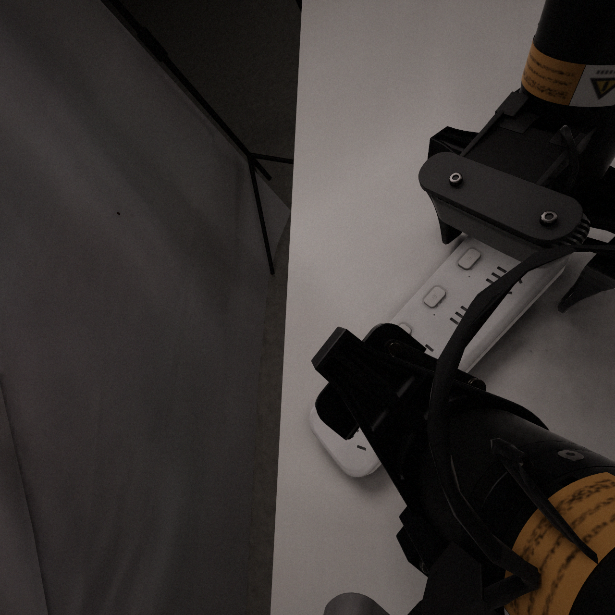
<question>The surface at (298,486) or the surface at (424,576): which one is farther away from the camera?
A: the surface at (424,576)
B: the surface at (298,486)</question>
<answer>B</answer>
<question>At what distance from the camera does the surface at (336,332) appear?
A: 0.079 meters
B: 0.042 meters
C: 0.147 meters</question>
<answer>C</answer>
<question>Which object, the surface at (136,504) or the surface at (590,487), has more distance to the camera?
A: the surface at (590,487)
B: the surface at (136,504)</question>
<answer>B</answer>
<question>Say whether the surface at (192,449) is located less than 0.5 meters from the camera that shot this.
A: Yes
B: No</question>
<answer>B</answer>
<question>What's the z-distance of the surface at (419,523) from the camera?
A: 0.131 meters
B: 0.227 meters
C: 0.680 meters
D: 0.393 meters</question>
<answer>A</answer>
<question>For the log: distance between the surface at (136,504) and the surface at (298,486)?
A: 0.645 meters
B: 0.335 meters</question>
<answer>A</answer>
